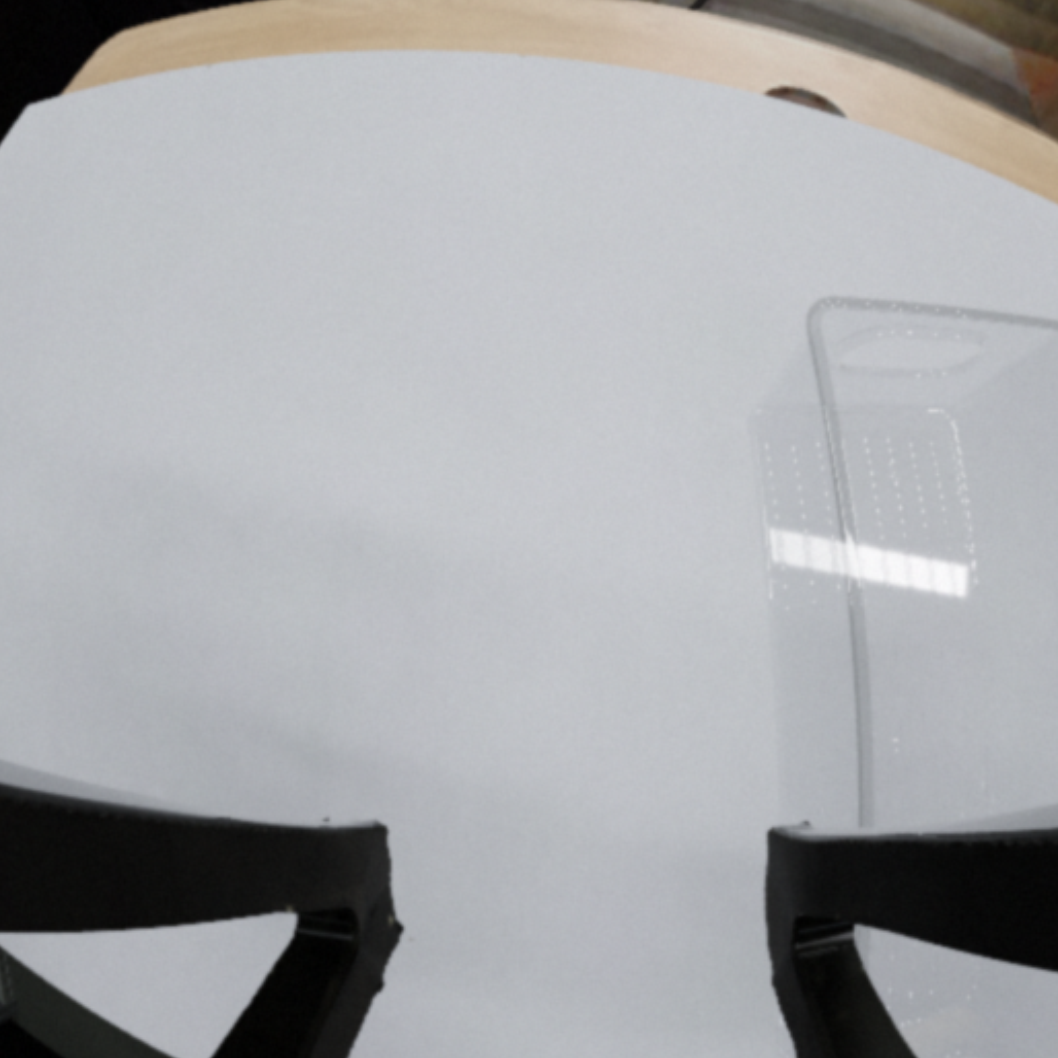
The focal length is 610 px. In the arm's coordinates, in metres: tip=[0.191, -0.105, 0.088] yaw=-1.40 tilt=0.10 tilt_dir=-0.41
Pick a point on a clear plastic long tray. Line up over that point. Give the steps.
Clear plastic long tray: at (912, 663)
Where the gripper would land: (569, 732)
Offset right in the picture ≈ 0.122 m
Offset up in the picture ≈ 0.017 m
Picture right, in the arm's axes = (cos(yaw), sin(yaw)) = (cos(-1.40), sin(-1.40)) = (0.170, -0.985)
Picture up, in the arm's axes = (-sin(yaw), cos(yaw)) = (0.985, 0.170)
Move = offset right · picture right + offset up · picture up = 0.122 · (0.170, -0.985) + 0.017 · (0.985, 0.170) = (0.037, -0.117) m
Goal = tip + move = (0.191, -0.105) + (0.037, -0.117) = (0.228, -0.222) m
Distance to move = √(0.037² + (-0.117)²) = 0.123 m
Already lined up (within 0.02 m)? 0.123 ≥ 0.02, so no
